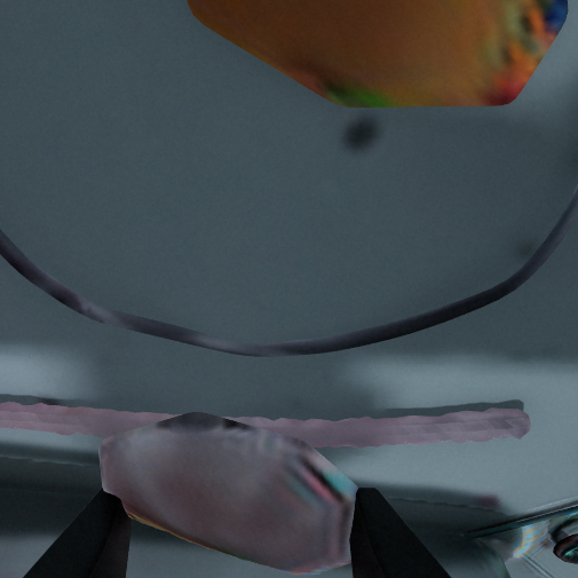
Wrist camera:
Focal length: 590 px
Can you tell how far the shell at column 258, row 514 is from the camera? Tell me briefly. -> Estimated at 90 mm.
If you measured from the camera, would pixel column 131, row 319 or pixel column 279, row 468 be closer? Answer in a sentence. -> It's pixel column 279, row 468.
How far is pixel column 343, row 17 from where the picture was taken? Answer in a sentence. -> It's 93 mm away.
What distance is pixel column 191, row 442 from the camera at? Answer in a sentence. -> It's about 84 mm away.
